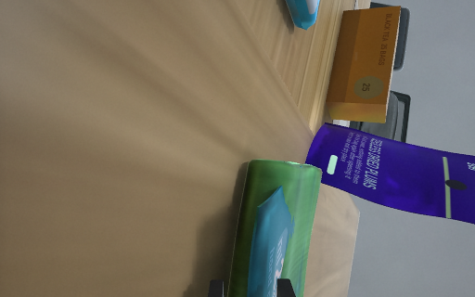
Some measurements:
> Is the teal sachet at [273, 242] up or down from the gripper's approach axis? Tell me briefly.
Shift up.
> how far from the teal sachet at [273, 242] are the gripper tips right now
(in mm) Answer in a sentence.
Measured from the fingertips, the teal sachet at [273, 242] is 31 mm away.
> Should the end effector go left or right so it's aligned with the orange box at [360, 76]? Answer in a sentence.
To grasp the orange box at [360, 76], the jaws have to slide right.
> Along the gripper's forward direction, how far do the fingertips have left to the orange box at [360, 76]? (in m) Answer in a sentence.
Counting only the direction the gripper points, the orange box at [360, 76] is ahead of the jaw tips by 0.274 m.
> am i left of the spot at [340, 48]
yes
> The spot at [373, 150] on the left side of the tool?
no
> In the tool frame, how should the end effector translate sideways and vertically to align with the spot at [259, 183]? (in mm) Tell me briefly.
Go 8 mm to the right and 50 mm up.
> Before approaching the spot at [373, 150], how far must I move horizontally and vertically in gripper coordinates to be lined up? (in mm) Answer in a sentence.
Move the gripper 168 mm to the right and 32 mm up.
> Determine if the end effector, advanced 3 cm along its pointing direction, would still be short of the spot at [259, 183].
yes
